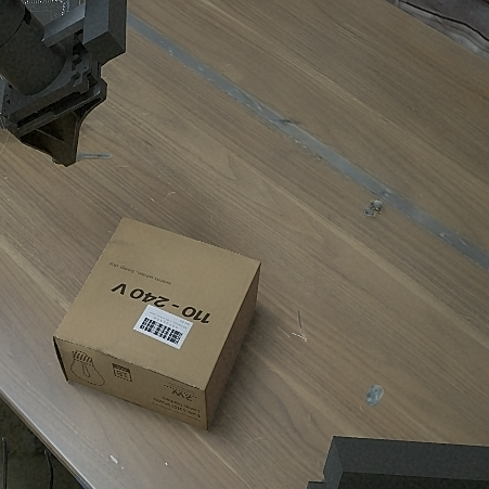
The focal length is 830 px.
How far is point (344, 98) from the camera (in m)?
1.03
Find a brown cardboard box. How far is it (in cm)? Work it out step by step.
Pixel: (165, 286)
Edges: (126, 401), (184, 236)
Size in pixels = sqrt((184 - 126)^2 + (401 - 236)^2) = 175 px
Physical size: about 17.3 cm
Depth = focal length * physical size / size in pixels = 830 * 17.3 / 175 = 82.1 cm
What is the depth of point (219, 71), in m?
1.06
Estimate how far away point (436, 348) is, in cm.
84.5
